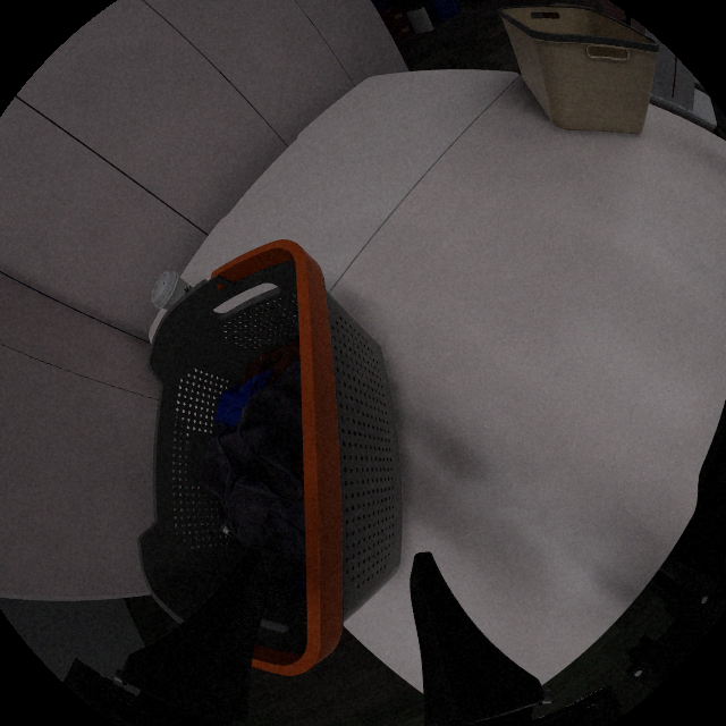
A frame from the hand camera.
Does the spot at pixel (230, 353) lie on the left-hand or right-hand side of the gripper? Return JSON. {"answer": "left"}
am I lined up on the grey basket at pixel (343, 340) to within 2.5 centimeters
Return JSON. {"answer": false}
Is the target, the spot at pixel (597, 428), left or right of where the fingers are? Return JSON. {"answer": "right"}
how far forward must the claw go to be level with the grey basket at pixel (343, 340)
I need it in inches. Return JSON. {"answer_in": 8}
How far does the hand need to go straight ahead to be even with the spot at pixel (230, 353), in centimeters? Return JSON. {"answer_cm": 34}
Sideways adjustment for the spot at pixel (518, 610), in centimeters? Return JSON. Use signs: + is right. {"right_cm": 18}
